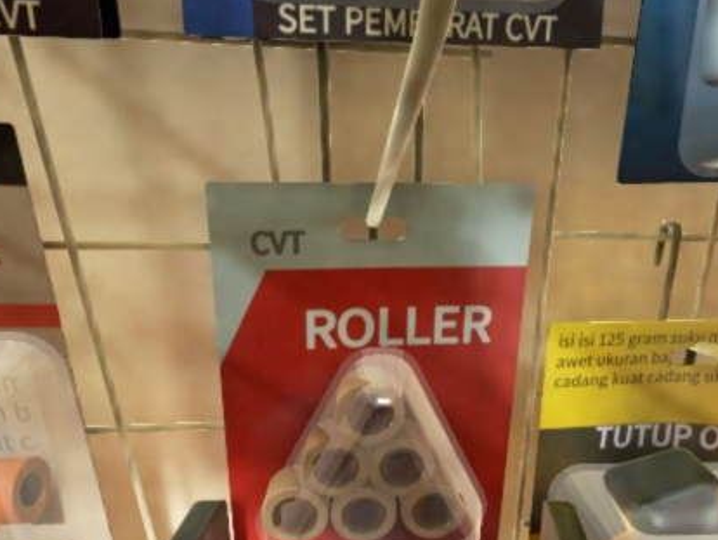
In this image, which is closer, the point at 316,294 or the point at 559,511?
the point at 559,511

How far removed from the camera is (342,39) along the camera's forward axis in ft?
0.364

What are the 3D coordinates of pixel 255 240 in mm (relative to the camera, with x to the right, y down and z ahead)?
(-24, -6, 134)

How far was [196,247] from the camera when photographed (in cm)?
13.8

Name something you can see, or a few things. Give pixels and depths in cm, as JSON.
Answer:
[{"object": "wire rack", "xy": [559, 127], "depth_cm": 13.2}]

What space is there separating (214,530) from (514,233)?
4.00 inches

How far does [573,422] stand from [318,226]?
0.090 m

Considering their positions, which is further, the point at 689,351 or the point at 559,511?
the point at 689,351

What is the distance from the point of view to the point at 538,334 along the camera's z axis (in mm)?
144

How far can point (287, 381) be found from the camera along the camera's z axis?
14.3cm

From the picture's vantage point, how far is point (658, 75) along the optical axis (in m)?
0.112

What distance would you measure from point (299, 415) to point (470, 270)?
6.1cm

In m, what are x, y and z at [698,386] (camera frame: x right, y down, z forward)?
(0.099, 0.034, 0.143)

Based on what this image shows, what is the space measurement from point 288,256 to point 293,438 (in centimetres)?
5.1

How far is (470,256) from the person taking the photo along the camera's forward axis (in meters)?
0.136

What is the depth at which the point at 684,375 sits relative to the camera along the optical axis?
0.466 ft

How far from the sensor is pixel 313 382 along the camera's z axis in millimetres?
143
